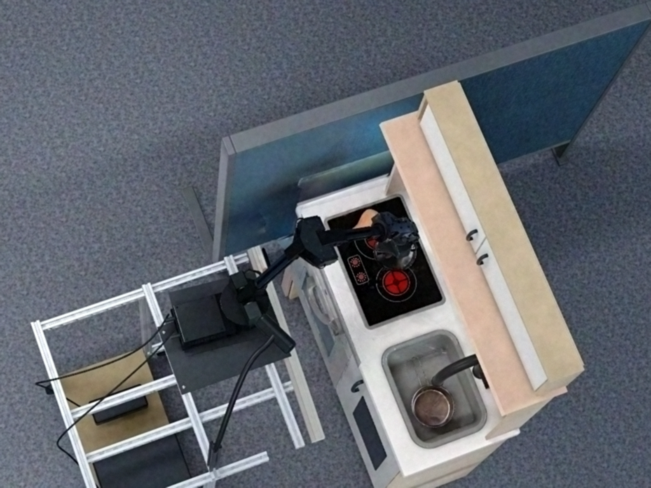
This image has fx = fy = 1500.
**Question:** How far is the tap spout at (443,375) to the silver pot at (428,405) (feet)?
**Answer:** 0.7 ft

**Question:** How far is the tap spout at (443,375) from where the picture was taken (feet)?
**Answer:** I'd say 10.5 ft.

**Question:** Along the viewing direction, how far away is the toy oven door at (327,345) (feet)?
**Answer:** The depth is 12.0 ft.

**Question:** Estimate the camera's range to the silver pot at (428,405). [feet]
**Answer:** Roughly 11.1 ft from the viewpoint.

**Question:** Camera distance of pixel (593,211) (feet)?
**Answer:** About 13.8 ft.

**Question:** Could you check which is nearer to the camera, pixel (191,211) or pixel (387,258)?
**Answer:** Pixel (387,258) is the nearer one.

